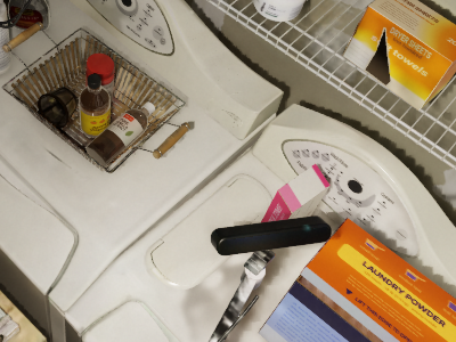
Prompt: Do you know how wide the orange box at (408, 60) is in centimetres?
Response: 19 centimeters

Prompt: Which is nearer to us in this shot, the orange box at (408, 60) or the dark container at (60, 112)?
Response: The orange box

